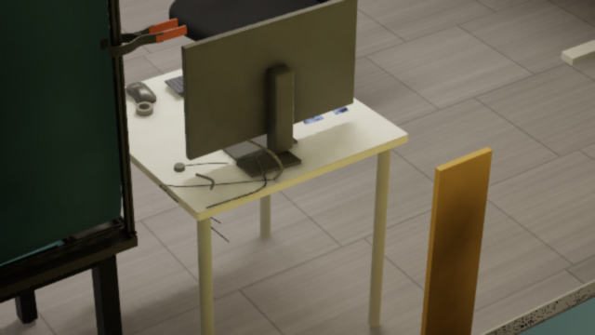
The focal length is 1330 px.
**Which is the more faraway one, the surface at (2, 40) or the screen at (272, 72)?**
the screen at (272, 72)

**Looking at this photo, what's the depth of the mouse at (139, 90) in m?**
3.86 m

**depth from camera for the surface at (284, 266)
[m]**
4.38 m

